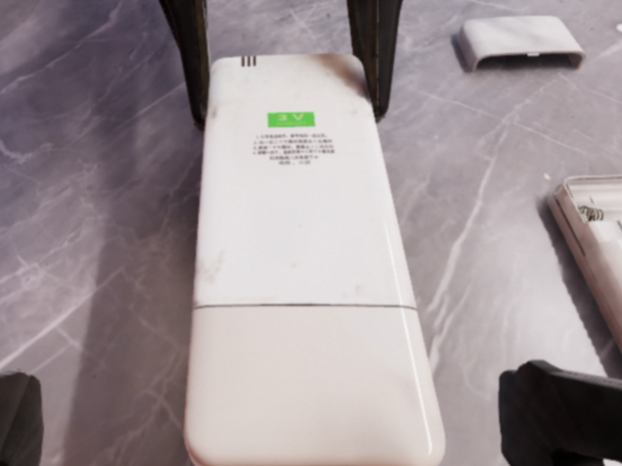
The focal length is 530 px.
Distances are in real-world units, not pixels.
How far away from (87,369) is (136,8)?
22.7 cm

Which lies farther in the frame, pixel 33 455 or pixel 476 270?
pixel 476 270

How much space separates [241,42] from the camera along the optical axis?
28.9 centimetres

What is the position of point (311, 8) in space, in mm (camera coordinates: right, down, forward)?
(-1, -134, 311)

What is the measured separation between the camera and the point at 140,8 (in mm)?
304

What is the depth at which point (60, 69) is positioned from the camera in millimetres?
266

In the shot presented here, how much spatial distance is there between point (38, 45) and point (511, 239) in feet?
0.859

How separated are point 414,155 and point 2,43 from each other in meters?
0.238

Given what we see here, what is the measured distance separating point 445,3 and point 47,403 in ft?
0.965

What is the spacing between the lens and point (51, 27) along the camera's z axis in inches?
11.33

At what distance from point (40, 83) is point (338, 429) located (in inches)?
9.40

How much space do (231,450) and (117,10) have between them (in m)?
0.281

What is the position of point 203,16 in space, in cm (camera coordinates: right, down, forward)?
(-3.5, -6.9, 16.2)

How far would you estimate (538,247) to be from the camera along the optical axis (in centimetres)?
22.4

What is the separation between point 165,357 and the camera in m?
0.182

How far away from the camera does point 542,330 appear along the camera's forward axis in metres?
0.203

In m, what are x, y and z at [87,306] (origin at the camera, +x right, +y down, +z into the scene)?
(-0.084, 0.028, 0.189)

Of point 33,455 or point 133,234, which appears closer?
point 33,455

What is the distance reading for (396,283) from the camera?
139 mm

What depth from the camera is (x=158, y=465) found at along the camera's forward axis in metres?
0.163
